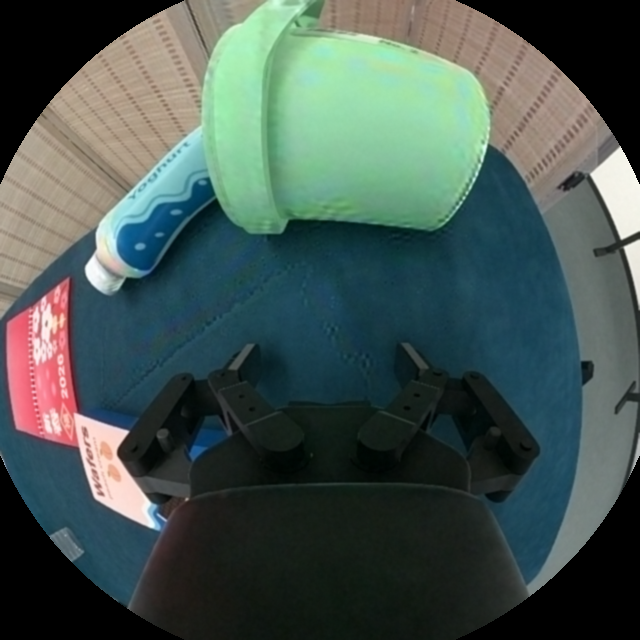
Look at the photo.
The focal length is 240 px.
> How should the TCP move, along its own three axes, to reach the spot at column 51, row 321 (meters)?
left: 0.363 m, up: 0.014 m, forward: 0.016 m
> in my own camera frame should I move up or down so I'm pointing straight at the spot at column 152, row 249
up
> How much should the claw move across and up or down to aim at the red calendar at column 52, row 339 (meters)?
left: 0.354 m, down: 0.008 m
